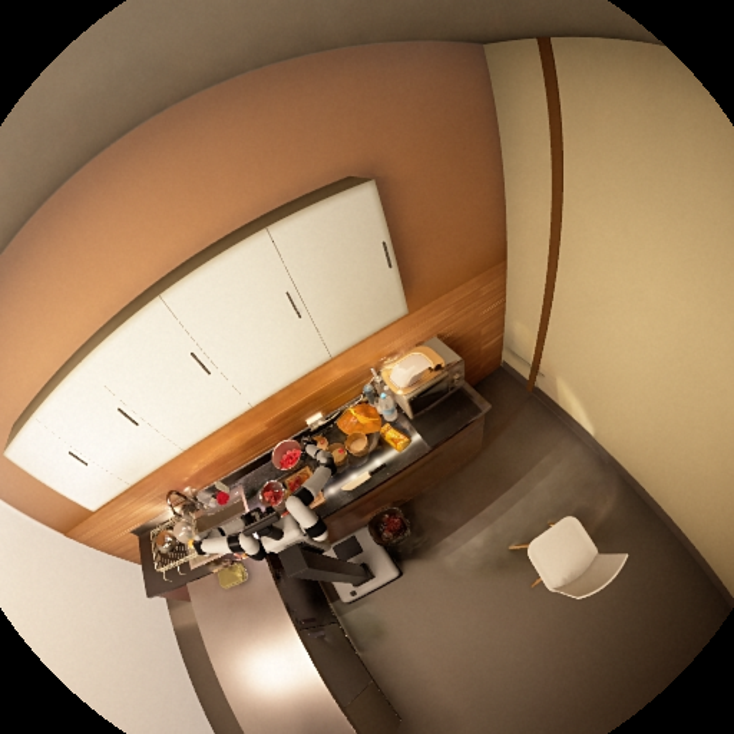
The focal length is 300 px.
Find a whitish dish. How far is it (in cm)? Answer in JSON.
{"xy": [407, 364], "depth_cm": 186.8}
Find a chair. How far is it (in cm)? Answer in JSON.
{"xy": [569, 559], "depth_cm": 126.6}
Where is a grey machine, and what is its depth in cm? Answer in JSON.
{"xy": [416, 404], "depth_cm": 179.8}
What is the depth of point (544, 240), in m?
1.56
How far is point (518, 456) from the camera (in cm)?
222.7
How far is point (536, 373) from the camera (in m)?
2.35
